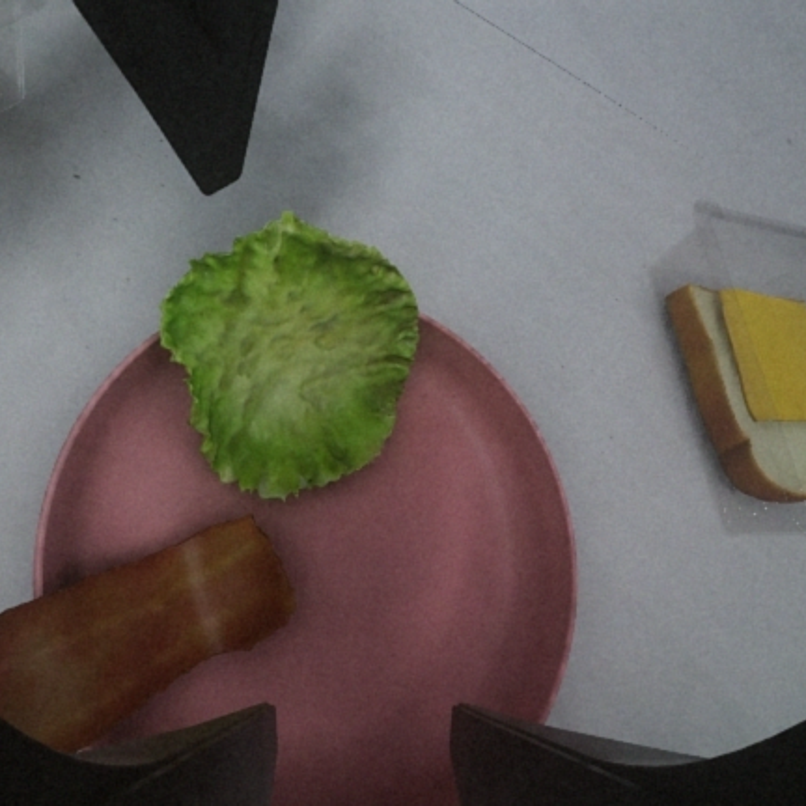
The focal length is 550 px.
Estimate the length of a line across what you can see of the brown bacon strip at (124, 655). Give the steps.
Physical span ≈ 4.5 cm
Edges: (90, 574), (145, 703)
Span in pixels = √((145 − 90)² + (703 − 574)²) = 140 px
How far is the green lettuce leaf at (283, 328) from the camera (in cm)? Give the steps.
Physical span ≈ 10.4 cm
Edges: (237, 235), (354, 469)
Span in pixels = √((354 − 237)² + (469 − 235)²) = 262 px
Distance from the camera = focal length × physical span ÷ span in pixels = 550 × 10.4 ÷ 262 = 21.8 cm
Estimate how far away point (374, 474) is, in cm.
24.7
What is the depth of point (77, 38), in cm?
27.6
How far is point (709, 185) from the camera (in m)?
0.429
